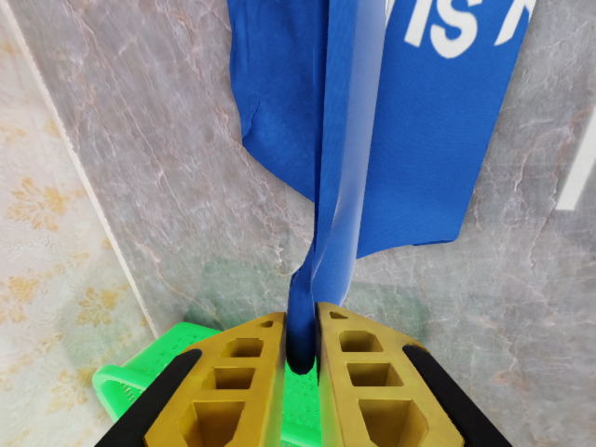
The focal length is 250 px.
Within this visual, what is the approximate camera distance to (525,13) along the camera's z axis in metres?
0.123

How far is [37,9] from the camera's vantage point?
8.05 inches

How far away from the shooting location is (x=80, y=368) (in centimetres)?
30.9

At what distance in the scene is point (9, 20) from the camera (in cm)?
22.3

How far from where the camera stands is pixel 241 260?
265 mm

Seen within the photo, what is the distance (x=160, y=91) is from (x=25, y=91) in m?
0.161

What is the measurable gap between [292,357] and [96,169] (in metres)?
0.299

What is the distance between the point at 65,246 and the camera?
28.6cm

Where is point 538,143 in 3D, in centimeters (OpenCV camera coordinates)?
(14.8, -4.9, 15.4)

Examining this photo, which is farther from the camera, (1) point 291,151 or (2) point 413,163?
(1) point 291,151

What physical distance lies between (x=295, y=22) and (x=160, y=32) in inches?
4.26

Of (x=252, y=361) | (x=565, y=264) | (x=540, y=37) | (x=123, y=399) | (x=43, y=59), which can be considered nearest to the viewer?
(x=252, y=361)

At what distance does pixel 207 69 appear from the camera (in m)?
0.188

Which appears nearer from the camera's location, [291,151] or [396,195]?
[396,195]

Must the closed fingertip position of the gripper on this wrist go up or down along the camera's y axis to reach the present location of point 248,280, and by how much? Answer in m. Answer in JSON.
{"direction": "down", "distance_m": 0.029}

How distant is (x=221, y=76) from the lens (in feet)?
0.617

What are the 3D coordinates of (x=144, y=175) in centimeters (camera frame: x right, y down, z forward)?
(-15.4, -4.8, 25.1)

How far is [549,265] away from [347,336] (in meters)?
0.204

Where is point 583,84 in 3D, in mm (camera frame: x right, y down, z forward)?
(156, -76, 137)

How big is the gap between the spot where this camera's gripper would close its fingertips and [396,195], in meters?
0.100

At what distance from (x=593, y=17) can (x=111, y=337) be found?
52.8 cm

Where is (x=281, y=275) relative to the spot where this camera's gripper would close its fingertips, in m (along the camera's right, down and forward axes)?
(-0.018, 0.019, 0.164)

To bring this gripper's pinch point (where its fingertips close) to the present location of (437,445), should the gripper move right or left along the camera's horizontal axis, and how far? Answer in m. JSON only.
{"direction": "right", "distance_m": 0.020}

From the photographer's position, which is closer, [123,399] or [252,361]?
[252,361]

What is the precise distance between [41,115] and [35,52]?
0.208 feet

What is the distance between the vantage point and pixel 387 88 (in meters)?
0.126

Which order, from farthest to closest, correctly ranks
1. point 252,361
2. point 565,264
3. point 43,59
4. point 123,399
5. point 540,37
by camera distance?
point 123,399 → point 43,59 → point 565,264 → point 540,37 → point 252,361
